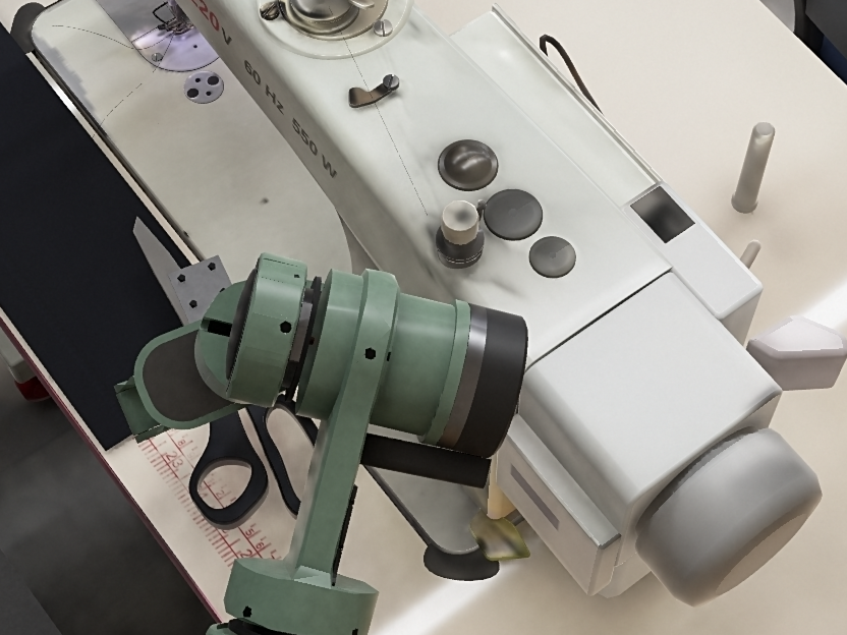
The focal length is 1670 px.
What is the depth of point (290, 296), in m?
0.599
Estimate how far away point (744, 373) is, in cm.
78.1
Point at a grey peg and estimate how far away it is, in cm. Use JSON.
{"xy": [749, 179], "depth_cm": 104.8}
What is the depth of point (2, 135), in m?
1.067
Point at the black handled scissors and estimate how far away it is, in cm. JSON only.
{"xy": [222, 445], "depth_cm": 92.7}
